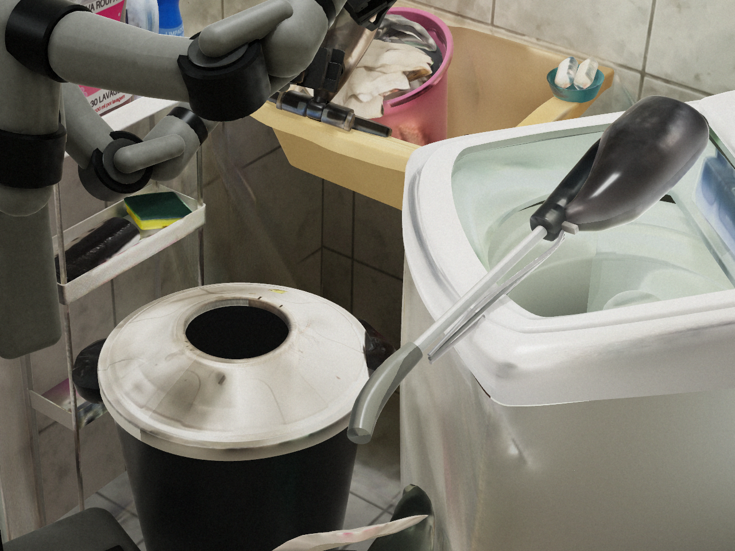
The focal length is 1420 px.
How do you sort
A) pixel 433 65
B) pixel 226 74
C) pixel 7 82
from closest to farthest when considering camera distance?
pixel 226 74 < pixel 7 82 < pixel 433 65

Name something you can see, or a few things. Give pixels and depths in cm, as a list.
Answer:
- white round bin lid (162,402): 217.6 cm
- white soap bar (587,72): 236.3 cm

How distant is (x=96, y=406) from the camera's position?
248.2 cm

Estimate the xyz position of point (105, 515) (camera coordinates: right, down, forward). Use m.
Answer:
(-0.454, 0.415, 2.456)

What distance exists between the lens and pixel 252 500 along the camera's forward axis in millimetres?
2214

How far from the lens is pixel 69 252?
236.6 centimetres

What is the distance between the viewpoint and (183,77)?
1455mm

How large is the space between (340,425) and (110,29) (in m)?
0.882

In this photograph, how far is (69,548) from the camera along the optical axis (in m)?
2.379

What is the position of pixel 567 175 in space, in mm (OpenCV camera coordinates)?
(264, -132, 1873)

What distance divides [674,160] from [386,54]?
2.428 ft

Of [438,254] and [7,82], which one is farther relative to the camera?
[438,254]

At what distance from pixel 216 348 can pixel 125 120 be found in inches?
19.23

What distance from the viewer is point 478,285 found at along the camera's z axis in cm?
174.1

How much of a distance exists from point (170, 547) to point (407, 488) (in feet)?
1.705

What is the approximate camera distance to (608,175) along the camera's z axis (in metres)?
1.821

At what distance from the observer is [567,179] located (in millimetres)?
1863

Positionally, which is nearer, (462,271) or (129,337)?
(462,271)
